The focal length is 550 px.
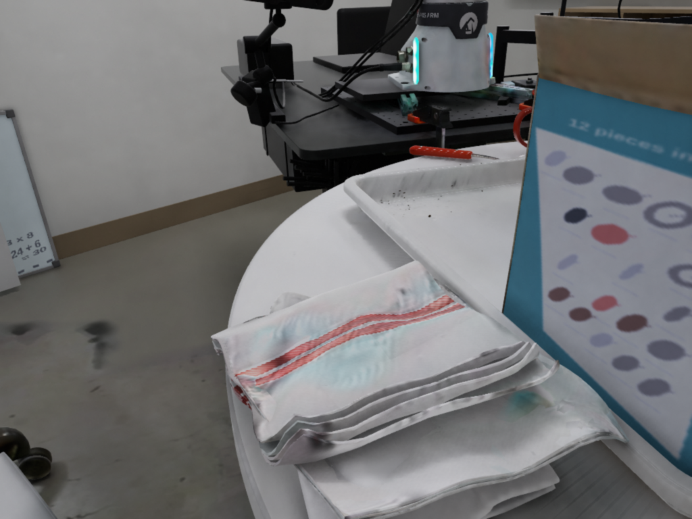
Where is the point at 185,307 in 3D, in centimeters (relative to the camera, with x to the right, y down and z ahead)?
(-55.0, 16.3, 187.4)

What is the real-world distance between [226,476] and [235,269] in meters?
1.020

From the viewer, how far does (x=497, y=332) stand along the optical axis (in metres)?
0.278

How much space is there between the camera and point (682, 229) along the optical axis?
21.9 centimetres

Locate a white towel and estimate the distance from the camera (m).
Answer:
(424, 354), 0.279 m

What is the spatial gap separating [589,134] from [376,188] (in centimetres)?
33.6

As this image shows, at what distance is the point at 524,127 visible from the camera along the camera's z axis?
87.4 cm

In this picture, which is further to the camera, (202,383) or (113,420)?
(202,383)

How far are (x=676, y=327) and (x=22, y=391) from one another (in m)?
1.654

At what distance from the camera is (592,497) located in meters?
0.249

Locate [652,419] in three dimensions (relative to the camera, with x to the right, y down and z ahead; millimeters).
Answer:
(138, 72, 246)

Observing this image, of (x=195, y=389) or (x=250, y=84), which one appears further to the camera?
(x=195, y=389)

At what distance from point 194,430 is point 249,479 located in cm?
117.0

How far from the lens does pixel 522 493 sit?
239 mm

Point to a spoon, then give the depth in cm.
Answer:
(461,155), 73.2 cm

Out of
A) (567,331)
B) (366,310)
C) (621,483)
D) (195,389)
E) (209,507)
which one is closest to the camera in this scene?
(621,483)

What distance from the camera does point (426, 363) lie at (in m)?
0.272

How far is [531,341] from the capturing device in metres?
0.306

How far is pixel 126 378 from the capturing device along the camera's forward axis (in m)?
1.532
